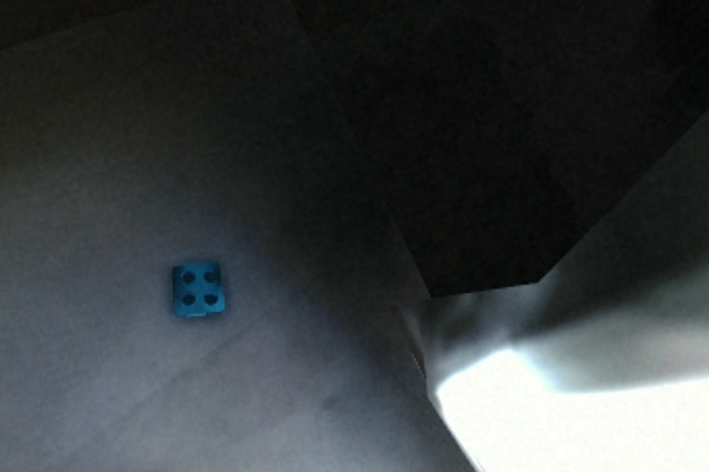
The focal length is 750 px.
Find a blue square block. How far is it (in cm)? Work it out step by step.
Pixel: (204, 287)
Opposite edges: (194, 264), (200, 315)
Size in pixels = sqrt((200 - 194)^2 + (315 - 264)^2) = 51 px
Real size ≈ 4.6 cm
Distance = focal length * real size / size in pixels = 750 * 4.6 / 51 = 67.6 cm
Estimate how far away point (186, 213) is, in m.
0.695
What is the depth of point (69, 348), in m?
0.658
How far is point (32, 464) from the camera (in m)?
0.633
